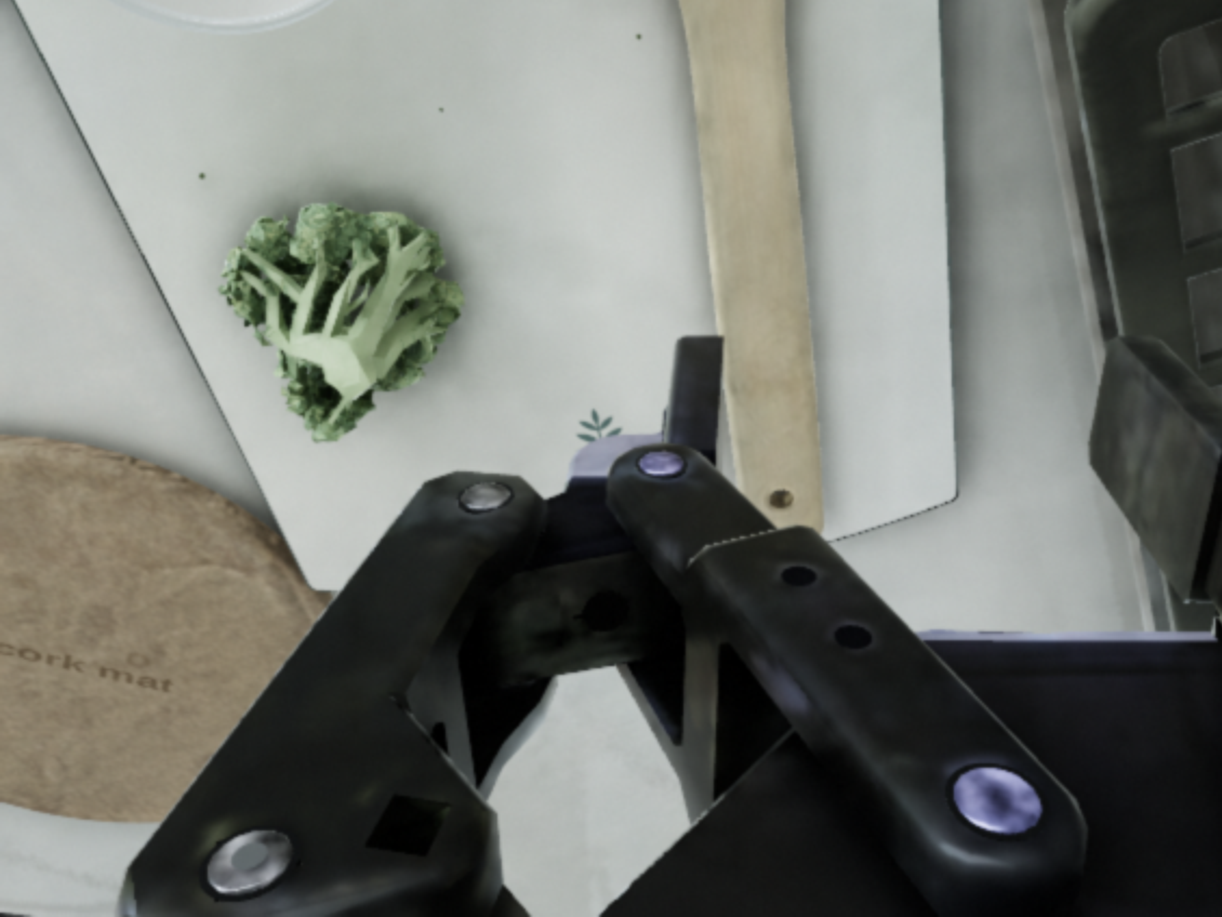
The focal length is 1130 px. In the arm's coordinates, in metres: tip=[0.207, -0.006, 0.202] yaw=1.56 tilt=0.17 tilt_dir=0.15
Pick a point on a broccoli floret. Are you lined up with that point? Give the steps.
Broccoli floret: pixel (340, 355)
Spot straight below the gripper: (808, 80)
Error right in the picture: about -0.116 m
Error up in the picture: about -0.057 m
Picture right, in the arm's axes = (cos(yaw), sin(yaw)) = (cos(1.56), sin(1.56)) = (0.011, 1.000)
Picture up, in the arm's axes = (-sin(yaw), cos(yaw)) = (-1.000, 0.011)
Move = error right * picture right + error up * picture up = -0.116 * (0.011, 1.000) + (-0.057) * (-1.000, 0.011) = (0.056, -0.117) m
Goal = tip + move = (0.207, -0.006) + (0.056, -0.117) = (0.263, -0.123) m
Length of the move = sqrt(0.056^2 + (-0.117)^2) = 0.130 m
Lined up (within 0.02 m)? 0.130 >= 0.02, so no
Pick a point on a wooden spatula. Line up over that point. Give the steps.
Wooden spatula: pixel (742, 81)
Spot straight below the gripper: (808, 80)
Error right in the picture: about -0.016 m
Error up in the picture: about 0.003 m
Picture right, in the arm's axes = (cos(yaw), sin(yaw)) = (cos(1.56), sin(1.56)) = (0.011, 1.000)
Picture up, in the arm's axes = (-sin(yaw), cos(yaw)) = (-1.000, 0.011)
Move = error right * picture right + error up * picture up = -0.016 * (0.011, 1.000) + 0.003 * (-1.000, 0.011) = (-0.003, -0.016) m
Goal = tip + move = (0.207, -0.006) + (-0.003, -0.016) = (0.204, -0.022) m
Length of the move = sqrt((-0.003)^2 + (-0.016)^2) = 0.016 m
Lined up before moving (within 0.02 m)? 0.016 < 0.02, so yes
